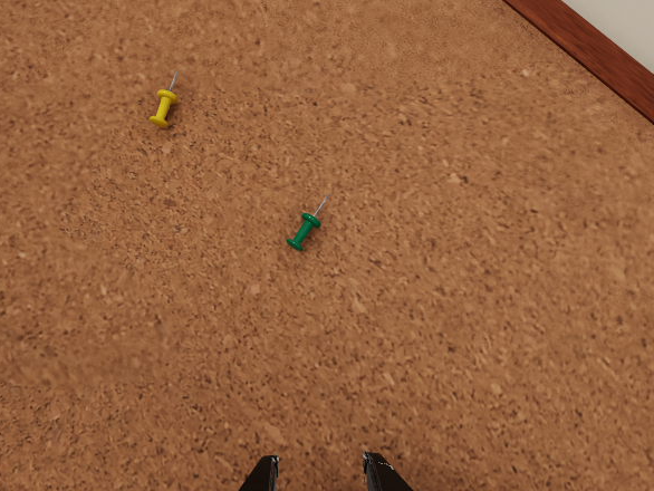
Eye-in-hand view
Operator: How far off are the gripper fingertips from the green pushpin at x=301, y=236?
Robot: Approximately 7.6 cm
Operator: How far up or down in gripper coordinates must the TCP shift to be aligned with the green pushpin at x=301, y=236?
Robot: 2.5 cm up
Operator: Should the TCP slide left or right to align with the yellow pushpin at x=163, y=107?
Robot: Left
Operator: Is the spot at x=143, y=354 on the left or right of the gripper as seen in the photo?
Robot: Left
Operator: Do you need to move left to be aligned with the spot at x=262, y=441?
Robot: Yes
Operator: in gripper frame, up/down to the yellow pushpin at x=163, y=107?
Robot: 6.3 cm up
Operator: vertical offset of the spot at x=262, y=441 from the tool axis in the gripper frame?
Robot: 2.8 cm down
